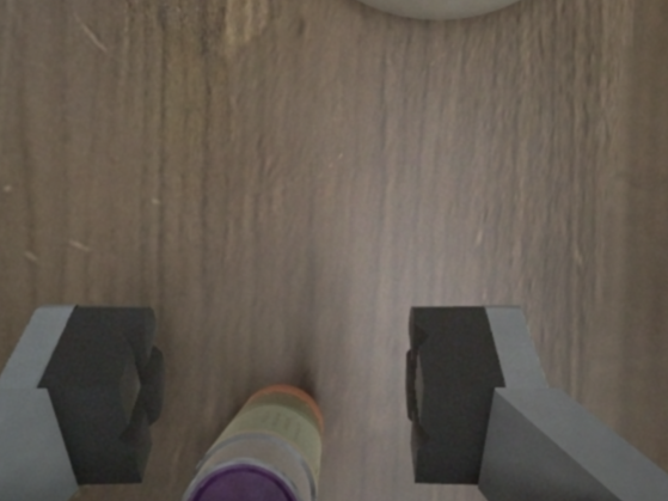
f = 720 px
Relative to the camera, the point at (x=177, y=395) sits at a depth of 231mm.
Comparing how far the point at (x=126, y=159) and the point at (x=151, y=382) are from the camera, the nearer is the point at (x=151, y=382).
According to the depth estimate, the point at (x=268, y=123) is 235mm from the camera.
